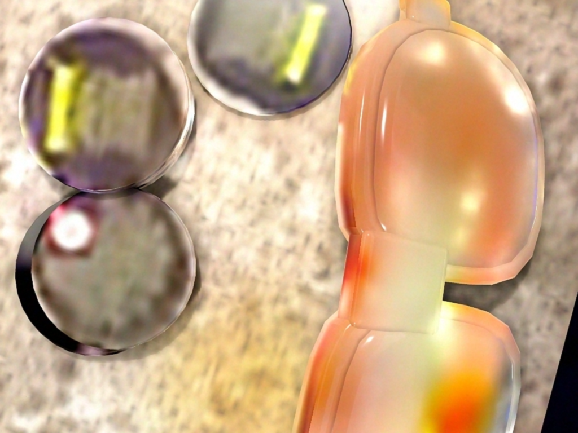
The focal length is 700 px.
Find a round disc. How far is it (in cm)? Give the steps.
Pixel: (75, 116)
Edge pixels: (57, 179), (150, 29)
Size in the image = √((150 − 57)² + (179 − 29)²) = 176 px
True size ≈ 4.1 cm
Depth = focal length × true size / size in the image = 700 × 4.1 / 176 = 16.3 cm
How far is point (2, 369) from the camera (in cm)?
16.7
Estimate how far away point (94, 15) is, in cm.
17.3
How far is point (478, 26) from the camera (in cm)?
16.4
